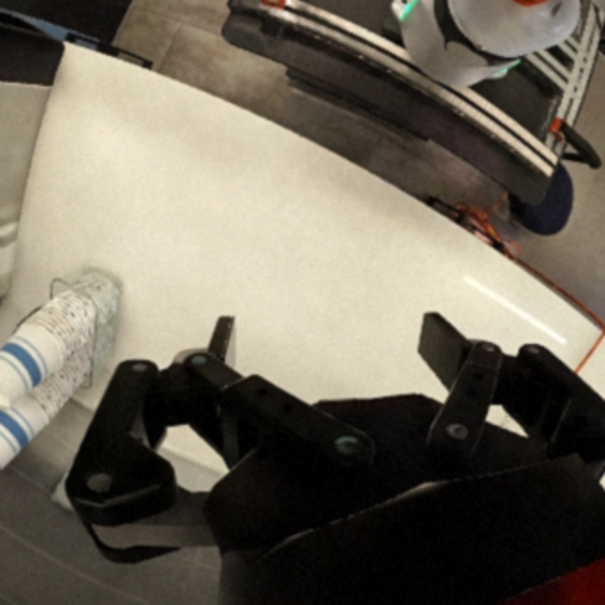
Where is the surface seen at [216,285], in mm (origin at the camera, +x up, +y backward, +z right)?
(27, -580, -143)

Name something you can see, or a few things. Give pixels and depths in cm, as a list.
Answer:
- clear tray (98, 288): 51.3 cm

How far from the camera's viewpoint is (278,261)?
55.9 centimetres

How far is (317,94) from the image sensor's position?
1165 millimetres

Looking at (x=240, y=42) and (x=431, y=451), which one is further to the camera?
(x=240, y=42)

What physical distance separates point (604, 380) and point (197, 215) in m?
1.04

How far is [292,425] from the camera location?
76 millimetres

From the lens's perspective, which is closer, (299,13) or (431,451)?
(431,451)

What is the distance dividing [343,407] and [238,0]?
546 mm

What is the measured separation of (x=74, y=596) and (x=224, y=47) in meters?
1.60

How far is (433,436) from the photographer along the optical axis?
0.243 ft

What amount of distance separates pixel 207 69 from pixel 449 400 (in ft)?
4.71

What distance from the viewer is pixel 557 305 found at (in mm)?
589

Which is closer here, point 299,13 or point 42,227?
point 299,13

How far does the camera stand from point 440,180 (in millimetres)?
1302

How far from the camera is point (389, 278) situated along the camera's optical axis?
56.8cm

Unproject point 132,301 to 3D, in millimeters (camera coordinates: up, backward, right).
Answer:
(-5, -601, -311)

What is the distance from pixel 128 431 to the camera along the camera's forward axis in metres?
0.07
